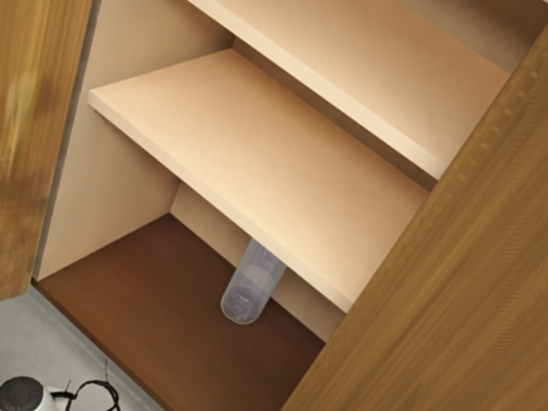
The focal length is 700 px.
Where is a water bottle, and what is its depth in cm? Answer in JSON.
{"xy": [247, 289], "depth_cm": 114.9}
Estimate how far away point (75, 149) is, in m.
0.966
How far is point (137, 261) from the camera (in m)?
1.234
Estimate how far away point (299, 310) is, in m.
1.261
